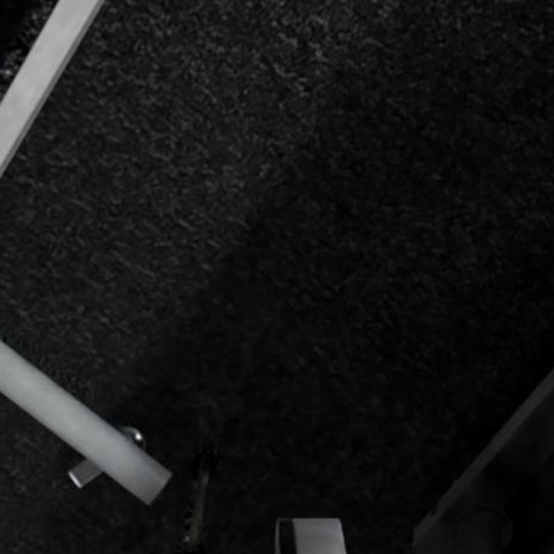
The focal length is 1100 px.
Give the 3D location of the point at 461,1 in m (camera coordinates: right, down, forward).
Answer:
(0.154, -0.230, 0.953)

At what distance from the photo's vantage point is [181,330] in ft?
3.556

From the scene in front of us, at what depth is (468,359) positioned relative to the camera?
1041 mm

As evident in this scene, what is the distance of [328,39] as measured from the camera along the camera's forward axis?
3.216 ft

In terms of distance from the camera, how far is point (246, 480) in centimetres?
111.9

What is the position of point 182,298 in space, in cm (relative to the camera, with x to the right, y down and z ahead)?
(-9.3, 2.1, 107.4)

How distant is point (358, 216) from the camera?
1020 millimetres

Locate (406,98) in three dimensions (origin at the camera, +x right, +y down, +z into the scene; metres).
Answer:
(0.113, -0.155, 0.983)

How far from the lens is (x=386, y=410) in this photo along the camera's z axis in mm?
1070

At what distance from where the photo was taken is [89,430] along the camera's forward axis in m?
1.018

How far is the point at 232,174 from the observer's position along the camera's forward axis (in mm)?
1030

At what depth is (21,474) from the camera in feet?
3.824
